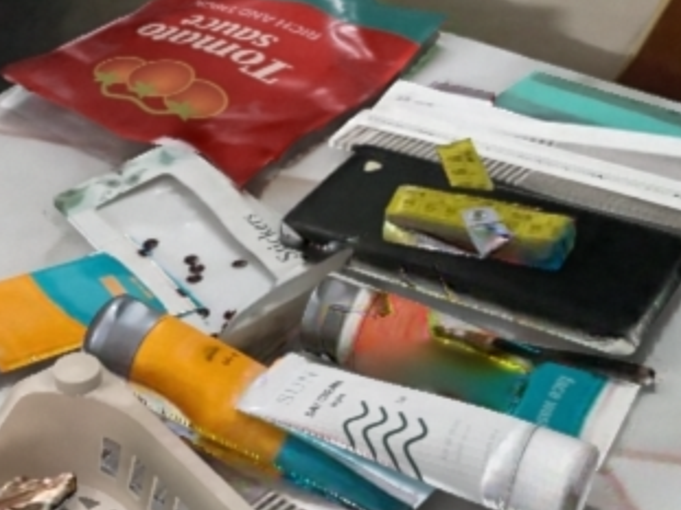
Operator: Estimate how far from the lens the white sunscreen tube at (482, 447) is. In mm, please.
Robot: 591 mm.
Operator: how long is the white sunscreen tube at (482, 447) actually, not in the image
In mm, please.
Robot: 127 mm.
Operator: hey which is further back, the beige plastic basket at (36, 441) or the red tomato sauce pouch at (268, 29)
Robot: The red tomato sauce pouch.
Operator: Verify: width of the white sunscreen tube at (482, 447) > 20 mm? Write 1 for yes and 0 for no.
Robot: 1
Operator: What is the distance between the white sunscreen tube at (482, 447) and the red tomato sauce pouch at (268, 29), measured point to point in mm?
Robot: 353 mm.
